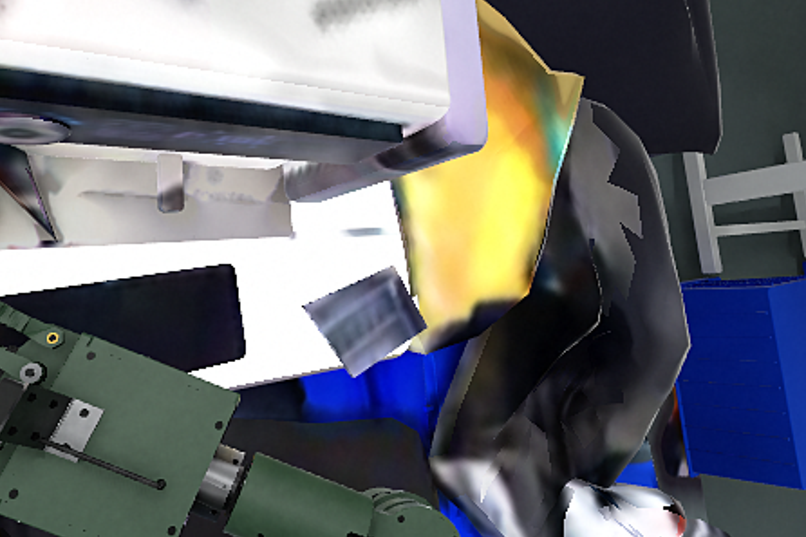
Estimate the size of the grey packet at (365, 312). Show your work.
Actual span ≈ 7.7 cm
Edges: (348, 285), (391, 351)
Apparent span = sqrt((391 - 348)^2 + (351 - 285)^2) = 79 px
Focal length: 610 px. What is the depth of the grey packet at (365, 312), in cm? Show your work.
Depth = focal length * actual span / apparent span = 610 * 7.7 / 79 = 59.5 cm
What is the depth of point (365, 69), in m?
0.320
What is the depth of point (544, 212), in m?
0.707
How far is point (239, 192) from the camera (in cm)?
51.2
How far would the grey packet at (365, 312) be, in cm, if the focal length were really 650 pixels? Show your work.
Depth = focal length * actual span / apparent span = 650 * 7.7 / 79 = 63.4 cm
